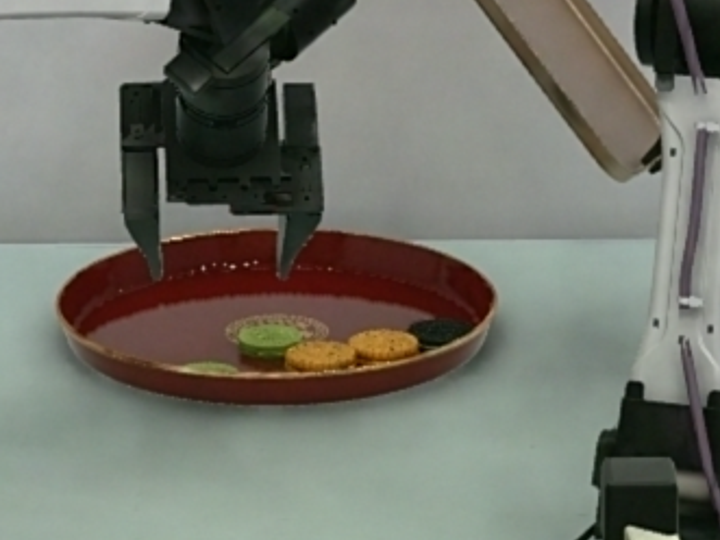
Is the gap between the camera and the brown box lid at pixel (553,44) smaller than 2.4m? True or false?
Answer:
False.
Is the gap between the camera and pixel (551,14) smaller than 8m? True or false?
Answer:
True.
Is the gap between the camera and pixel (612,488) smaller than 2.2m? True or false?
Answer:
False.
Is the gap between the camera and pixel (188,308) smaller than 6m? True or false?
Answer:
True.
